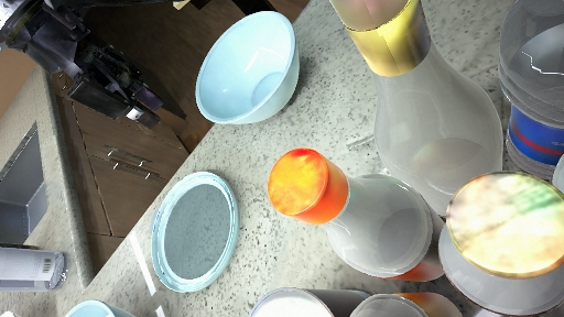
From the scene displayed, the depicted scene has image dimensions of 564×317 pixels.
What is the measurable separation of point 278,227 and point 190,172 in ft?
0.741

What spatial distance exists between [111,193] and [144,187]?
0.171m

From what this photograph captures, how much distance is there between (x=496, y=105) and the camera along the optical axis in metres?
0.321

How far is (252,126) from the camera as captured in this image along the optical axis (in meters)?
0.511

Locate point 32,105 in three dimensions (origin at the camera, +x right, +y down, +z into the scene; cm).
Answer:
(-101.7, -21.8, 125.9)

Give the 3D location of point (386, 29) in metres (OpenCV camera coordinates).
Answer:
(0.039, -0.049, 0.117)

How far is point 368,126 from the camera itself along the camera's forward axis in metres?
0.394

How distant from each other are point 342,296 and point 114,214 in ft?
2.781

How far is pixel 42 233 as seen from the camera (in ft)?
2.668

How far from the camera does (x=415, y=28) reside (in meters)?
0.122

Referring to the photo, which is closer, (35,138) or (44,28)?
(44,28)

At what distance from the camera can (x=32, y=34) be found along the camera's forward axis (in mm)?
331

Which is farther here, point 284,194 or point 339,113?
point 339,113

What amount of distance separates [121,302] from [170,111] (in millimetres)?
1621

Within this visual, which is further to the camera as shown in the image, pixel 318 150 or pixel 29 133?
pixel 29 133

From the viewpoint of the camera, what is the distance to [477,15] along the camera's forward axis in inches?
14.31

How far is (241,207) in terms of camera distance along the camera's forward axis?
46.6 cm
